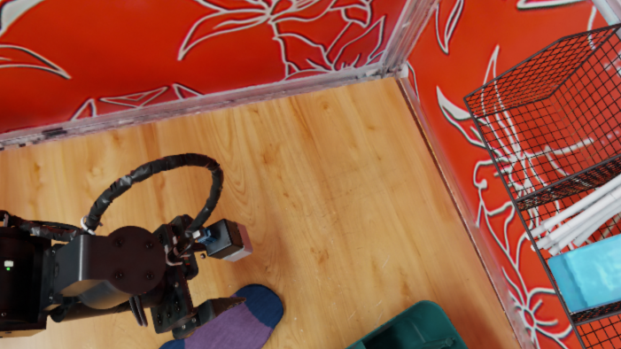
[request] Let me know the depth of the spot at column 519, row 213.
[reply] 40.6 cm
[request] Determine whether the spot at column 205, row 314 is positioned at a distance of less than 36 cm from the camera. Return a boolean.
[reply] false
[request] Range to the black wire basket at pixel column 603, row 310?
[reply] 39.2 cm
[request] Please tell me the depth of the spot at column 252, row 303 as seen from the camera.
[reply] 64.3 cm
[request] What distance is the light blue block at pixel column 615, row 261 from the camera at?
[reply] 39.5 cm
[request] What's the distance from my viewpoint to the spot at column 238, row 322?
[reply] 62.9 cm
